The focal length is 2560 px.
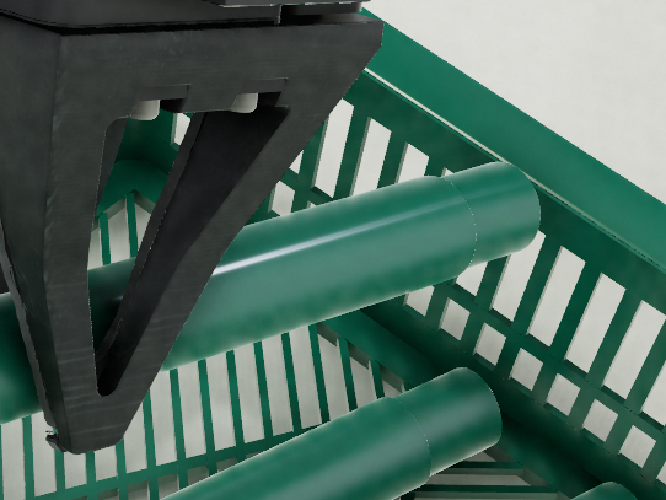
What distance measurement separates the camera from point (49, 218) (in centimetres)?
38.6

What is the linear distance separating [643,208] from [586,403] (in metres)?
0.05

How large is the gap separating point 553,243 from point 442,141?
0.03 metres

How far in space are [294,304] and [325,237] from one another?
0.01 meters

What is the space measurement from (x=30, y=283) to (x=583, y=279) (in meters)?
0.17

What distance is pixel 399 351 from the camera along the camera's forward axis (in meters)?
0.58

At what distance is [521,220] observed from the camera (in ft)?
1.63

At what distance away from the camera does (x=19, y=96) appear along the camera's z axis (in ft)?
1.23

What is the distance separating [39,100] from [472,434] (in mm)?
194

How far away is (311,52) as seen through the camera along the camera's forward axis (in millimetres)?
401

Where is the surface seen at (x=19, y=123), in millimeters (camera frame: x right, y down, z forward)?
(-46, -19, 379)

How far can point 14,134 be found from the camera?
38.1 cm

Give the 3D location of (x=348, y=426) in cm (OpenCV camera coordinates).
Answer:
(0.3, 3.7, 53.0)

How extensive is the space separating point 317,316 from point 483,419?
3.56 inches

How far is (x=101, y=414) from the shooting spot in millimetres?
416

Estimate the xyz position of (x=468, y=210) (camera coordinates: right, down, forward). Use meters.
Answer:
(0.026, -0.007, 0.485)

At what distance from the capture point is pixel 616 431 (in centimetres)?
55.0

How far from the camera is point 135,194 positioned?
1.964 ft
